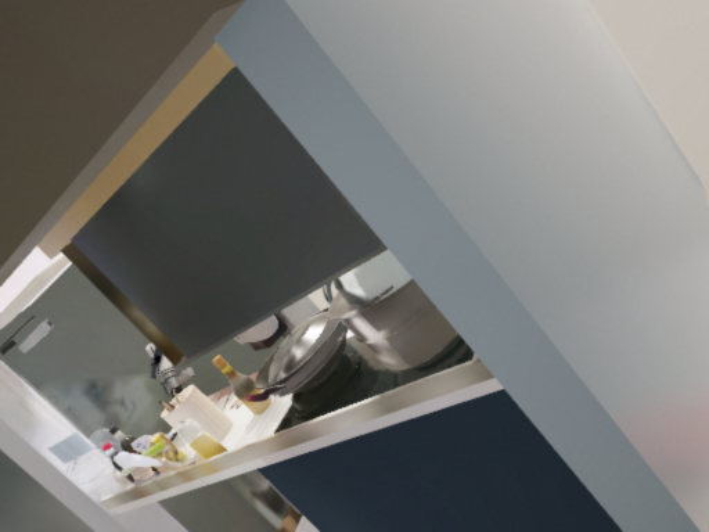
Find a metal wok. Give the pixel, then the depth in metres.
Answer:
(261, 381), 1.820 metres

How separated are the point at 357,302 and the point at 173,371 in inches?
50.20

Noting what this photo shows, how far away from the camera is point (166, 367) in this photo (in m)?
2.397

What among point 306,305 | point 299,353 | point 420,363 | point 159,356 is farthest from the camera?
point 306,305

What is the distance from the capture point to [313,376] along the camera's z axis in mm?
1624

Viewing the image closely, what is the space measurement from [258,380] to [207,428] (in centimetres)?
40.8

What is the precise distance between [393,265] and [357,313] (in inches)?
5.94

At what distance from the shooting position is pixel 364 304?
1.388 m

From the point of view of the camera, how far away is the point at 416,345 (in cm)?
142.4

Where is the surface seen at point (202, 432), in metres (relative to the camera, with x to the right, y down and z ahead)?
(-0.484, 0.533, 1.921)

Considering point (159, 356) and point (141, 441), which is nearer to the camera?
point (159, 356)

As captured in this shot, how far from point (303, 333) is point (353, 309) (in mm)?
344

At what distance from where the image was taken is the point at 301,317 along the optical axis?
8.491 ft

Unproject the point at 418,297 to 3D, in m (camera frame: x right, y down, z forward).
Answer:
(0.149, 0.072, 1.397)

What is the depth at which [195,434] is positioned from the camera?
1901mm

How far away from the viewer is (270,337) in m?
2.500

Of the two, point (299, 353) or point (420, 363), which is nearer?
point (420, 363)

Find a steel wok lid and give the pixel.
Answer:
(299, 349)

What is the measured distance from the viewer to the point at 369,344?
4.873 feet
